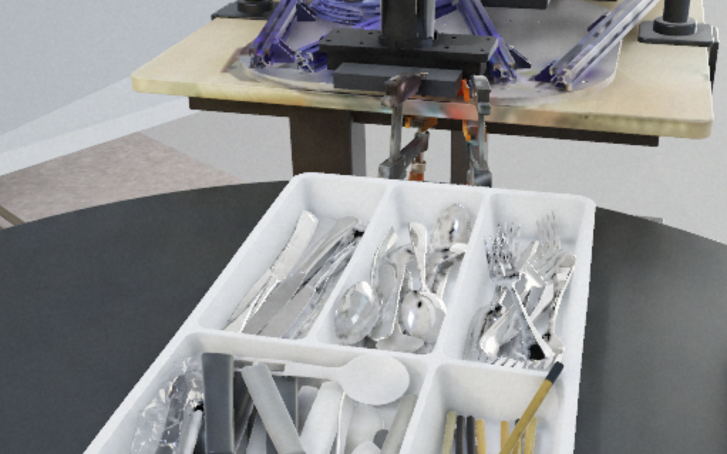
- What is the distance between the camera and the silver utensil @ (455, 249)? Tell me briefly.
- Roughly 0.840 m.
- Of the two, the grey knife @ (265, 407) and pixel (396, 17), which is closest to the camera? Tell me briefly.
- The grey knife @ (265, 407).
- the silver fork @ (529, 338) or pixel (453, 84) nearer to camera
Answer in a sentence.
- The silver fork @ (529, 338) is closer to the camera.
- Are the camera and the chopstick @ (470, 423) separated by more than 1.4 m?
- No.
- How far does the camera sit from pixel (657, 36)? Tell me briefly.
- Estimated at 1.255 m.
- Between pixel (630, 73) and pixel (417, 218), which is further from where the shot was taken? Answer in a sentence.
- Pixel (630, 73) lies farther out.
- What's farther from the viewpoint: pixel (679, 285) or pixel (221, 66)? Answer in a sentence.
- Pixel (221, 66), it's more distant.
